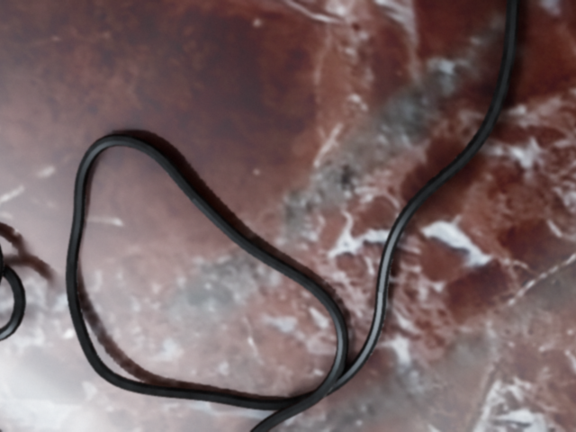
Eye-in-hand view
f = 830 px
- What's the distance to pixel (412, 411) from the camera position? Measure in inches. A rough figure will do. Use a full sentence.
- In this image, the depth of pixel (412, 411) is roughly 7 inches.
- How far away from the viewer does the power cord at (508, 57) sit? Measure in inches. A rough figure will do. Use a full sentence.
- The power cord at (508, 57) appears at a camera distance of 6 inches.
- Say the depth of pixel (204, 319). Measure in inches. A rough figure will do. Use a full sentence.
- As far as I can tell, pixel (204, 319) is 7 inches from the camera.
- distance from camera to pixel (14, 179)? Measure in inches. A rough figure will do. Use a full sentence.
- The distance between the camera and pixel (14, 179) comes out to 7 inches.
- Camera-to-pixel (71, 248) range? Measure in inches. A rough figure will do. Use a full sentence.
- In this image, the depth of pixel (71, 248) is roughly 7 inches.
